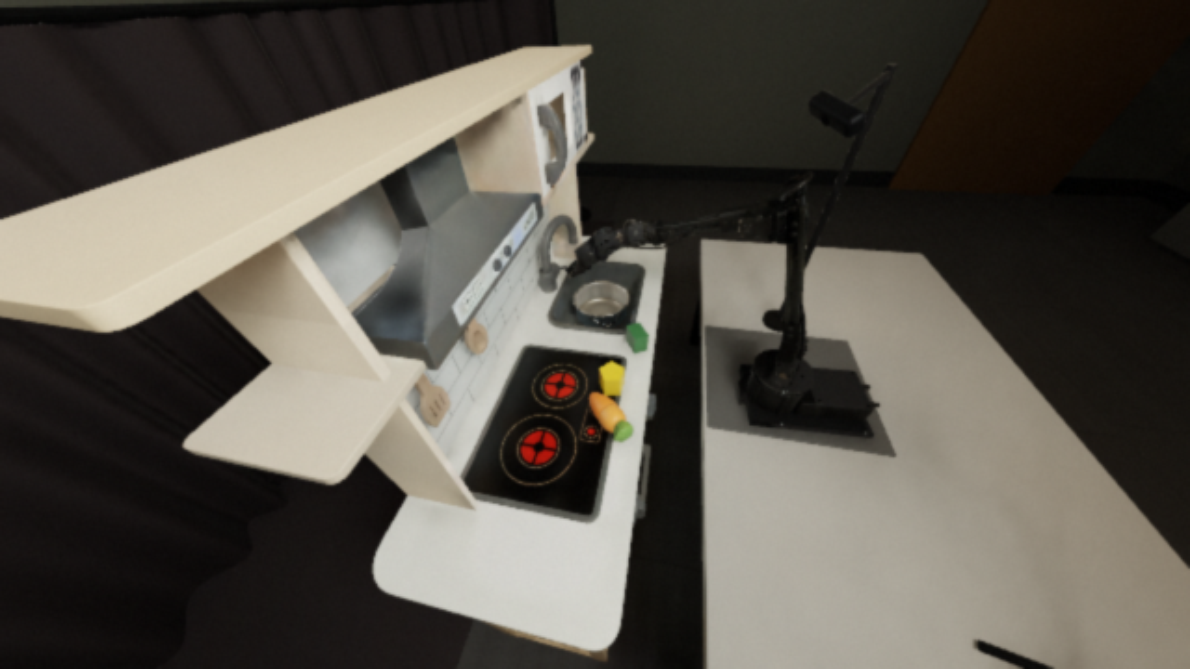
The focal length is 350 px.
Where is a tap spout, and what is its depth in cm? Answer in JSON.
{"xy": [551, 229], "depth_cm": 69.2}
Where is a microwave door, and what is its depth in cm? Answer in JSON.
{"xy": [558, 108], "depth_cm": 51.8}
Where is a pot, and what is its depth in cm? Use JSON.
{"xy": [595, 303], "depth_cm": 81.8}
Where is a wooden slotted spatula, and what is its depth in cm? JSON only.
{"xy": [432, 406], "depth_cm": 41.4}
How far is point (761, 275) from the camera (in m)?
0.982
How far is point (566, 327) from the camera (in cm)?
67.4
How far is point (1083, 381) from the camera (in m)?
1.194
